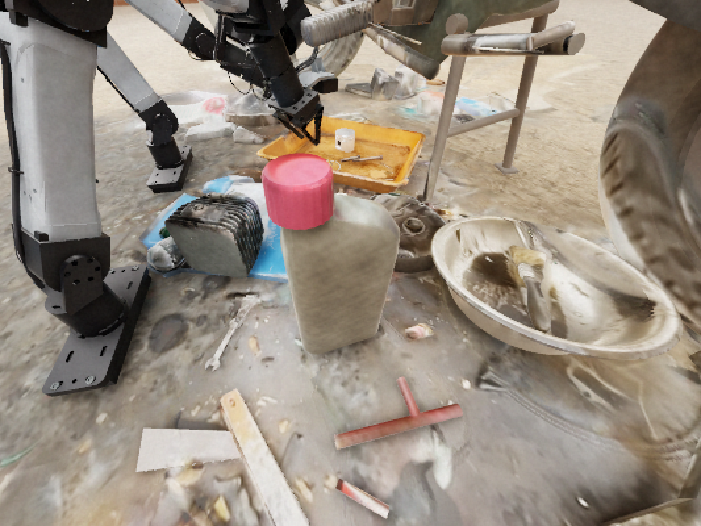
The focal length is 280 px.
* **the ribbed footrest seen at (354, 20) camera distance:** 40 centimeters.
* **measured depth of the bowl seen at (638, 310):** 37 centimeters.
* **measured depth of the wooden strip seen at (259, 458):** 29 centimeters.
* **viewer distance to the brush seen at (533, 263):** 45 centimeters.
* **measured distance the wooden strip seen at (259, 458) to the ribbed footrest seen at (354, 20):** 58 centimeters.
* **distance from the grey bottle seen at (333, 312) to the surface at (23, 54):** 35 centimeters.
